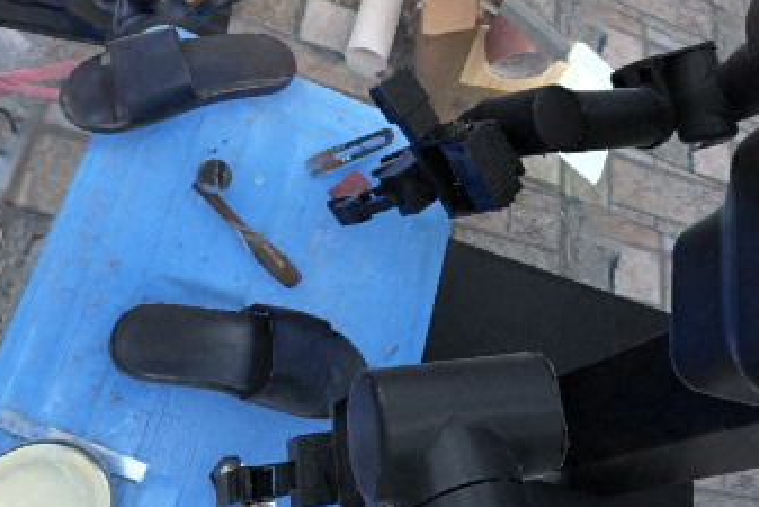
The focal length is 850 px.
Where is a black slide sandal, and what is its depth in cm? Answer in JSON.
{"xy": [140, 82], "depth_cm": 96.9}
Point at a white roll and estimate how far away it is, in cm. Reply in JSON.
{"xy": [386, 12], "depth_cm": 181.6}
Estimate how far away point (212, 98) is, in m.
1.044
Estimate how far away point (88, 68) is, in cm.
99.0
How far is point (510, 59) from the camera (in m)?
1.566
